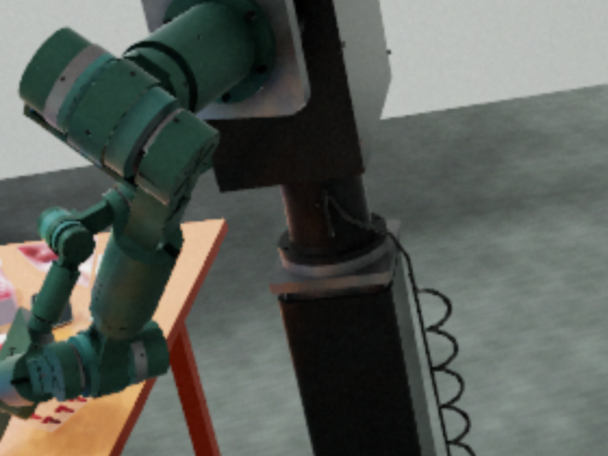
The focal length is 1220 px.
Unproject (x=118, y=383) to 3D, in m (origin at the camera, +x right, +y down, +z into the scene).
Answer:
(-0.192, 0.161, 1.244)

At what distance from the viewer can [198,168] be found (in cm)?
101.0

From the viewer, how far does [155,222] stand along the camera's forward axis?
1039 millimetres

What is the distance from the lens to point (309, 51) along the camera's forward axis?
1246 mm

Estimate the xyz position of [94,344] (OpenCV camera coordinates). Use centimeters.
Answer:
(-21.4, 11.9, 122.9)

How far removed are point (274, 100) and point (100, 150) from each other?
0.24 m

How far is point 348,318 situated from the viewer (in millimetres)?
1476

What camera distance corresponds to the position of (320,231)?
4.771 ft

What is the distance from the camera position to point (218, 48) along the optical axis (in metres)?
1.09

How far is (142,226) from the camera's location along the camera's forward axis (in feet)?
3.46

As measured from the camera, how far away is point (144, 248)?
1.07 metres

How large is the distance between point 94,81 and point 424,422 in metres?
0.81

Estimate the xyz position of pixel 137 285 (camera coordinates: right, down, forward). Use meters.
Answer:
(-0.151, 0.052, 1.095)

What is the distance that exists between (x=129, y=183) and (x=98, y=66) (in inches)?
4.22

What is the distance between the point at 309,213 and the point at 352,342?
170mm

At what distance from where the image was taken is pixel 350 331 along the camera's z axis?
148.4 centimetres
